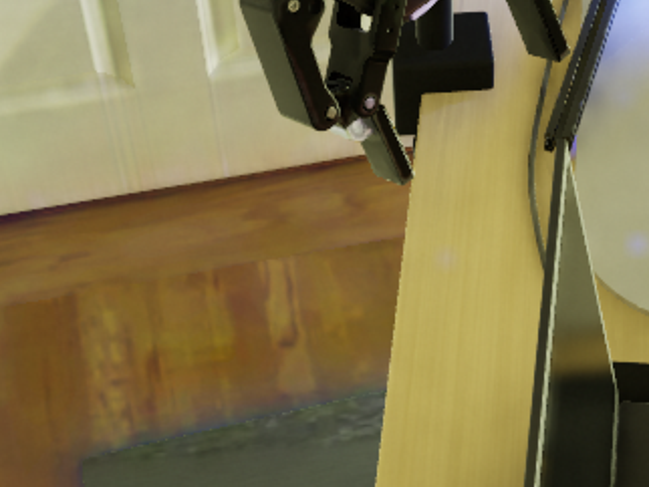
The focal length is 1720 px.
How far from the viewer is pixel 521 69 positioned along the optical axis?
136.4 cm

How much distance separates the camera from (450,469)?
1.133 meters

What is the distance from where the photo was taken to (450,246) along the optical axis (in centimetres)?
125.3

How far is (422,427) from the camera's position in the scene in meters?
1.155

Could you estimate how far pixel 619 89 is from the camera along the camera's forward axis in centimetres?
133.4

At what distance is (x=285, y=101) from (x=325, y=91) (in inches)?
0.77

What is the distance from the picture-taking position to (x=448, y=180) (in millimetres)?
1294

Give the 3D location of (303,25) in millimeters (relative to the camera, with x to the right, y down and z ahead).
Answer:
(-8, -84, 656)

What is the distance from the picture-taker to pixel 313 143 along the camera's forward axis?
8.082ft

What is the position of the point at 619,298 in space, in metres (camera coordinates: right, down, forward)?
(0.209, 0.039, 1.209)

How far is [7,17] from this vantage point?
7.157ft

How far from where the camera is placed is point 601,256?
4.033 ft

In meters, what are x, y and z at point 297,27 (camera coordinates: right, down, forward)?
(-0.010, -0.083, 0.654)
